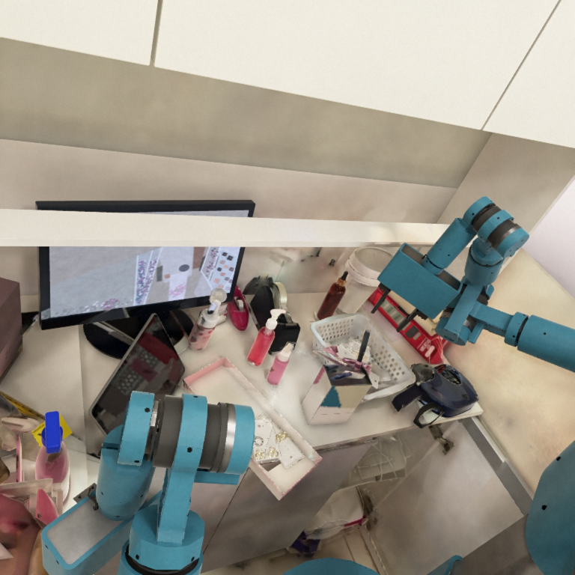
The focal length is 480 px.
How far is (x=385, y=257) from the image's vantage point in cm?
134.6

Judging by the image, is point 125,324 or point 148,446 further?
point 125,324

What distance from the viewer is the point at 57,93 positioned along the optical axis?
81.2 centimetres

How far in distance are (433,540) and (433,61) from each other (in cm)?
137.3

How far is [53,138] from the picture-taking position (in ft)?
2.829

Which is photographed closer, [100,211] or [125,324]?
[100,211]

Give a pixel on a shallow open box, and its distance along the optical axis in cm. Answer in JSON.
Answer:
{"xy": [224, 378], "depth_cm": 110.3}

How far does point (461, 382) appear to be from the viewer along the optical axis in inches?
50.77

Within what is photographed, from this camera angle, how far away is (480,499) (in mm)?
1290

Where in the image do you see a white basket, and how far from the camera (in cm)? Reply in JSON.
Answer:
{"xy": [359, 317], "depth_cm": 132.1}

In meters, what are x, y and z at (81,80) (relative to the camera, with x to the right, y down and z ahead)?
(-0.350, -0.352, 0.812)

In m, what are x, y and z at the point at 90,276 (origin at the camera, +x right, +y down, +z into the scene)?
(-0.391, -0.022, 0.947)

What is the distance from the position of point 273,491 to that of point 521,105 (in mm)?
797

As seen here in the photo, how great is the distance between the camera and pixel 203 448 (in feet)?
1.219

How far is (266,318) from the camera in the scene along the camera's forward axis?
124.1 cm

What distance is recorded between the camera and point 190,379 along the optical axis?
41.45 inches

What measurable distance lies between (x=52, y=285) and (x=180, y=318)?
336 millimetres

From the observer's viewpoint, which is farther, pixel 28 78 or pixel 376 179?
pixel 376 179

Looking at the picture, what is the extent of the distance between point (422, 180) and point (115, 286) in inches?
32.29

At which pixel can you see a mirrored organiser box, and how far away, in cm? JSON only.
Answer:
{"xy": [325, 406], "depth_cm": 104.1}
